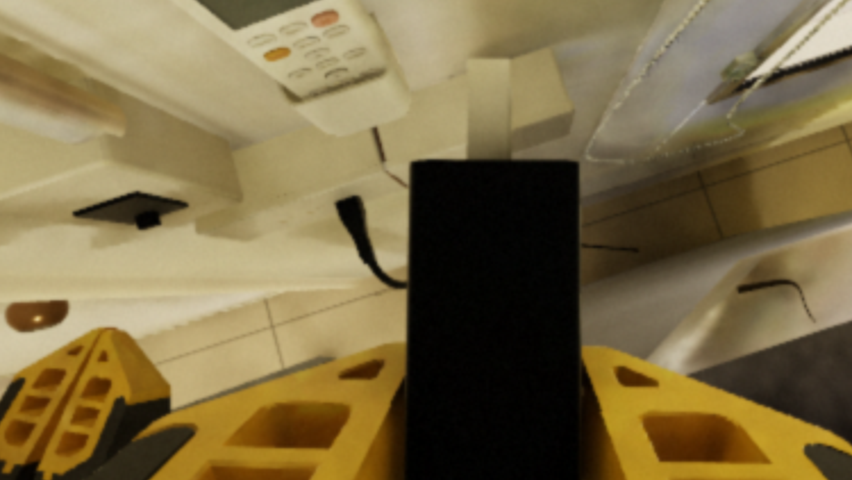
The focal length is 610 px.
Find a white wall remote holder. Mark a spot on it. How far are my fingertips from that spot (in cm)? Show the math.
Where the fingertips would meet: pixel (496, 369), depth ≈ 9.6 cm
White wall remote holder: pixel (389, 103), depth ≈ 30.8 cm
Forward = object depth − fingertip depth = 30.8 − 9.6 = 21.2 cm
Right of the fingertips ≈ -5.4 cm
Down from the fingertips ≈ -7.6 cm
Distance = √(forward² + right² + down²) = √(21.2² + (-5.4)² + (-7.6)²) = 23.2 cm
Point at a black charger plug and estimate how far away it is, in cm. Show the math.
Pixel: (514, 449)
Opposite edges: (406, 352), (581, 352)
Span in the image = 581 − 406 = 175 px
Physical span ≈ 2.2 cm
Depth = focal length × physical span ÷ span in the image = 610 × 2.2 ÷ 175 = 7.7 cm
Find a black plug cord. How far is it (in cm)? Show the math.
Pixel: (360, 237)
Opposite edges: (347, 198), (369, 263)
Span in the image = √((369 − 347)² + (263 − 198)²) = 69 px
Physical span ≈ 4.7 cm
Depth = focal length × physical span ÷ span in the image = 610 × 4.7 ÷ 69 = 41.6 cm
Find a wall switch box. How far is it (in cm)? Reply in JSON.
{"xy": [157, 178], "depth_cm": 27.8}
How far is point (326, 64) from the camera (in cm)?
25.2
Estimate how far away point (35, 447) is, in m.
0.258
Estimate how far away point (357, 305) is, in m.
1.616
